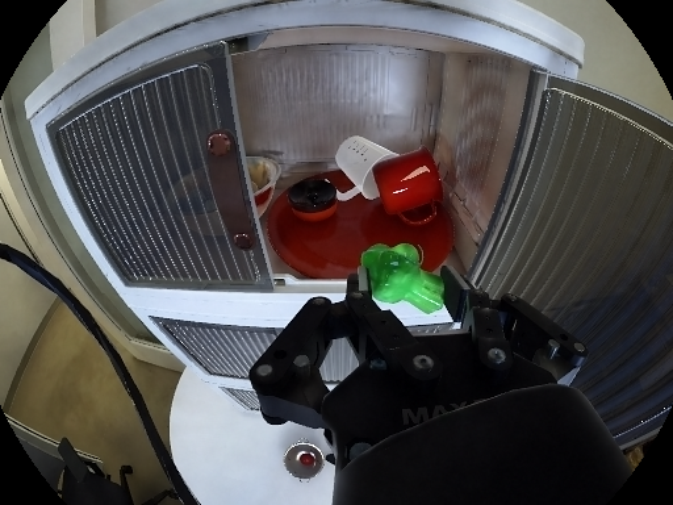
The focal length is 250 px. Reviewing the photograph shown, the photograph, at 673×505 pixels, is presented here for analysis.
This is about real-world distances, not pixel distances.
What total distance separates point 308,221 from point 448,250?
19.0cm

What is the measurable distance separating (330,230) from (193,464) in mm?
763

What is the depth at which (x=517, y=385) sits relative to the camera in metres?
0.06

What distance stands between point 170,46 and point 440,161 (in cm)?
39.3

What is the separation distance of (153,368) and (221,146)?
1923 millimetres

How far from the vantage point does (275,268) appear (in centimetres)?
30.5

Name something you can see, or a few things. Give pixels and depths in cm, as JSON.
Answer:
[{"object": "white stacked storage cabinet", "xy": [245, 400], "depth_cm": 52.9}, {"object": "green toy vegetable", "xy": [383, 262], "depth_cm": 14.5}, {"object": "red mug", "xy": [393, 175], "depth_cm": 31.0}, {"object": "white measuring cup", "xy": [354, 154], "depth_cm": 35.3}]

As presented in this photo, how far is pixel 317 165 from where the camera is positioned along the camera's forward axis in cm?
42.8

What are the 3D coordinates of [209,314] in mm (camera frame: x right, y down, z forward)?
(-143, 70, 257)

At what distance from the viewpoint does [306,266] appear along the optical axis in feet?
0.90

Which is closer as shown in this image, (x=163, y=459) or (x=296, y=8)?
(x=163, y=459)

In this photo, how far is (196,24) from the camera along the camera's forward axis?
3.26 inches

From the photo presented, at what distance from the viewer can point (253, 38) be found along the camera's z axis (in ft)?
0.33

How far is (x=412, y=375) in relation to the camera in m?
0.06

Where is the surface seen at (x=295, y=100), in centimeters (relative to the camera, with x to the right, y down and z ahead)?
(-6.6, -24.3, 35.4)

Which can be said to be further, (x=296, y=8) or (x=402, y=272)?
(x=402, y=272)

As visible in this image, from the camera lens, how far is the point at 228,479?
1.482ft

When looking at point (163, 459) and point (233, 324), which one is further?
point (233, 324)
